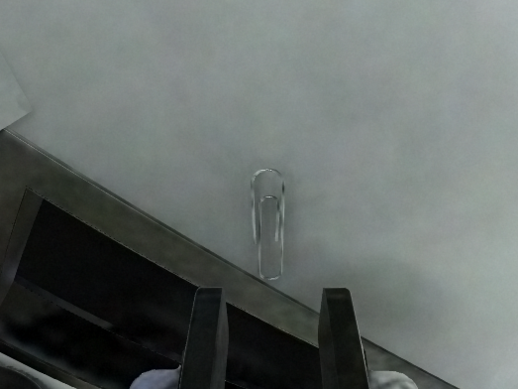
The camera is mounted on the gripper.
range to the spot at pixel (x=311, y=14) from gripper tips ... 3 inches
